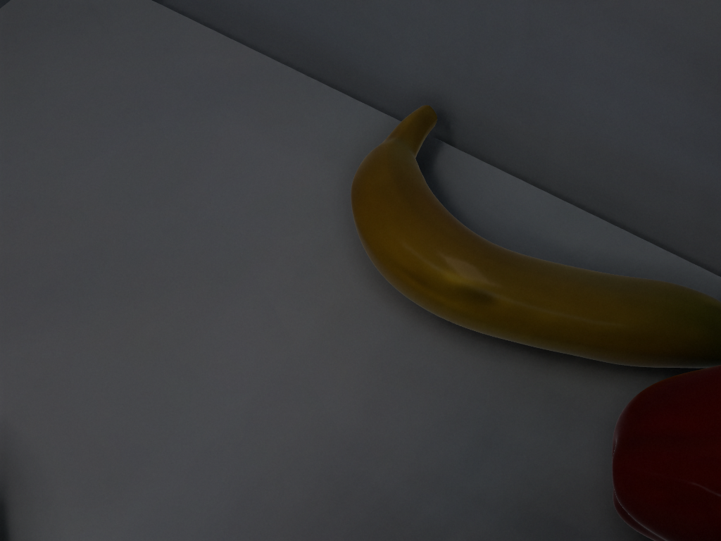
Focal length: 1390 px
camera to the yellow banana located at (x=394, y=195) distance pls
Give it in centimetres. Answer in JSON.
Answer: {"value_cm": 57.0}
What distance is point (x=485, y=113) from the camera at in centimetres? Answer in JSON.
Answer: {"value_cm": 61.9}
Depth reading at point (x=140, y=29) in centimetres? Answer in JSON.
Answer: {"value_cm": 70.0}
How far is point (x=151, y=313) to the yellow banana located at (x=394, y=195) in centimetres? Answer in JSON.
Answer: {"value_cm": 11.5}
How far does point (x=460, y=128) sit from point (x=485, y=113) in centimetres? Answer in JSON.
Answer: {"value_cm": 2.2}
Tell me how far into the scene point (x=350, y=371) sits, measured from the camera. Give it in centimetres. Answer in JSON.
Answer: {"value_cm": 56.7}
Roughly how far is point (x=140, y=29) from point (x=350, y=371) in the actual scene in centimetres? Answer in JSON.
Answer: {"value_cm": 23.5}
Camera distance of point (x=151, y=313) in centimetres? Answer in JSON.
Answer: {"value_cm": 59.1}
